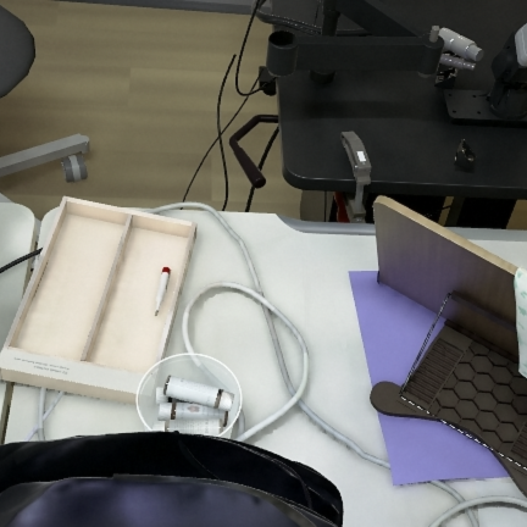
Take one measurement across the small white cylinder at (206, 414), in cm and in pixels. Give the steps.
True span ~ 6.5 cm
Opposite edges: (171, 409), (228, 417)
Apparent span = sqrt((228 - 171)**2 + (417 - 409)**2) = 58 px
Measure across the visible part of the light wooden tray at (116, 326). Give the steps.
True span ~ 18.6 cm
Opposite edges: (28, 283), (174, 321)
Apparent span = sqrt((174 - 28)**2 + (321 - 283)**2) = 151 px
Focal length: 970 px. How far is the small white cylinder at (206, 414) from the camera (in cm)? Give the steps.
Depth = focal length * true span / apparent span = 970 * 6.5 / 58 = 108.7 cm
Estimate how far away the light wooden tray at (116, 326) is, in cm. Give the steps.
Depth = focal length * true span / apparent span = 970 * 18.6 / 151 = 119.5 cm
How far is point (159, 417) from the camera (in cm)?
109.3
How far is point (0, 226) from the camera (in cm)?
130.2
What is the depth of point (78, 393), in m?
1.140
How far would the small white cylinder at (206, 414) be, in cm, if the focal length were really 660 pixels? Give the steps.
Depth = focal length * true span / apparent span = 660 * 6.5 / 58 = 74.0 cm
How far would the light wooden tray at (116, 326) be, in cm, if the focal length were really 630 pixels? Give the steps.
Depth = focal length * true span / apparent span = 630 * 18.6 / 151 = 77.6 cm
